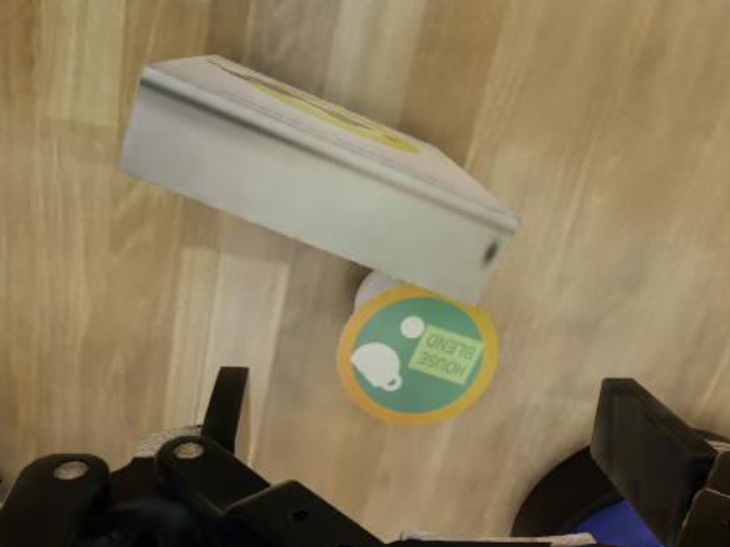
Compute the depth of the white box at x=323, y=147 in camera coordinates. It's about 12.8 cm away.
Report the depth value at the point at x=722, y=546. Depth: 8.6 cm.
i need the depth for the point at x=613, y=55 Looks like 22.2 cm.
Of the two, the point at x=274, y=78 and the point at x=301, y=216, which is closest to the camera? Should be the point at x=301, y=216.
Give an estimate of the distance between the point at x=274, y=78 and the point at x=301, y=216. Approximately 10.0 cm.
Which one is less deep in the scene, the point at x=690, y=394 or the point at x=661, y=39? the point at x=661, y=39
